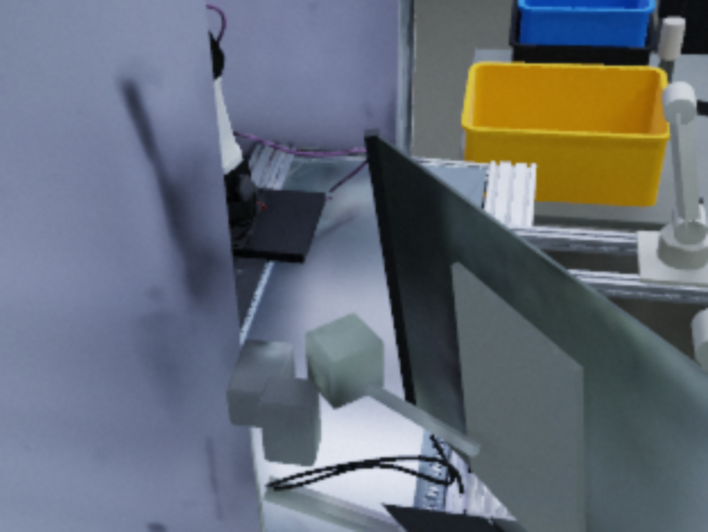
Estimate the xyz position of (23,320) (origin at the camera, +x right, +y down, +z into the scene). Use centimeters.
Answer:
(-31.0, 5.1, 97.0)

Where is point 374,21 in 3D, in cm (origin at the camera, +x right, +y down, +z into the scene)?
(3.7, -47.2, 208.0)

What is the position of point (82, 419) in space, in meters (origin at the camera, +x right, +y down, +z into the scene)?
(-0.271, 0.154, 1.042)

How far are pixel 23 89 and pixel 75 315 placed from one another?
0.233 metres

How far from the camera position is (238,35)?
2.137 m

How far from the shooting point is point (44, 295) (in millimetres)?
946

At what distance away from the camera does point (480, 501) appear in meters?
1.525

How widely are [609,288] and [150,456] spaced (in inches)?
40.93

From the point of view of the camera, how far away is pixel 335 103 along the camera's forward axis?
86.59 inches

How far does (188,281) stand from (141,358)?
0.114 m

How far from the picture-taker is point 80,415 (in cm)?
103.8

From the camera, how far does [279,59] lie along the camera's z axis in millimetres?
2158

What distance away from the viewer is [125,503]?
111.1 centimetres

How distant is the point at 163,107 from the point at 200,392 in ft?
0.992

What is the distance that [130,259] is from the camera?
90.0cm

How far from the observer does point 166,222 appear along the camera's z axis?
0.869 m
